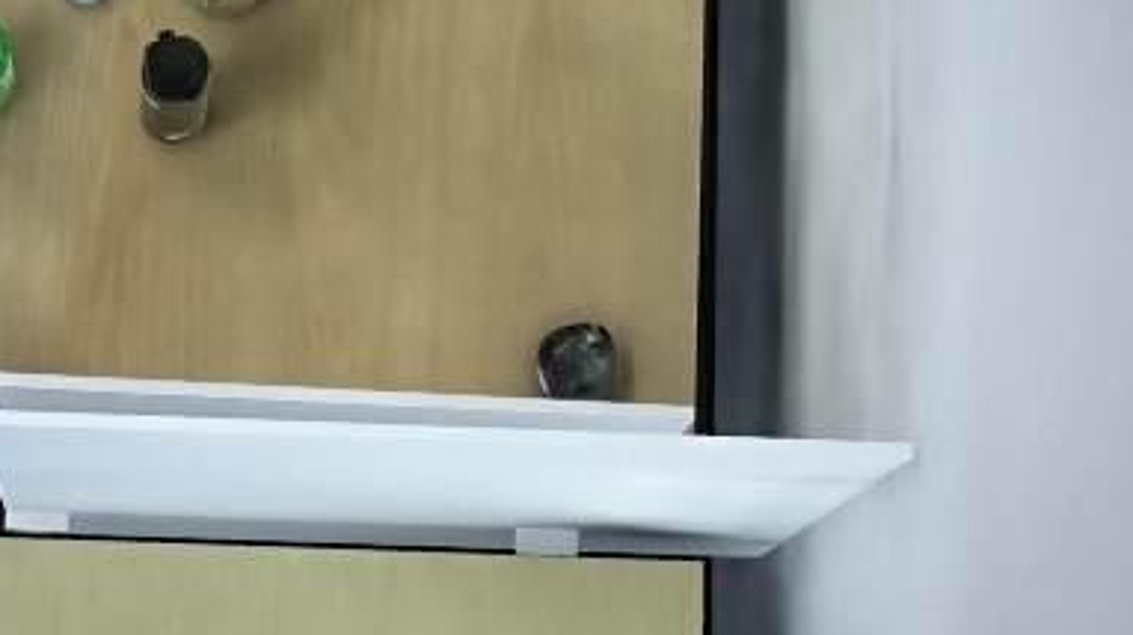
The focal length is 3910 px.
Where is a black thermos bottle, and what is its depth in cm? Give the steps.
Position in the image: (152, 117)
Opposite edges: (139, 115), (204, 118)
Span in the image = sqrt((204 - 139)^2 + (118 - 115)^2) = 65 px
True span: about 6.2 cm
Distance from the camera = focal length * true span / span in the image = 3910 * 6.2 / 65 = 373.0 cm
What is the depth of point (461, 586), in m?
3.724
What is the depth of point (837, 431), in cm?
358.5
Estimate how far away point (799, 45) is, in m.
3.916
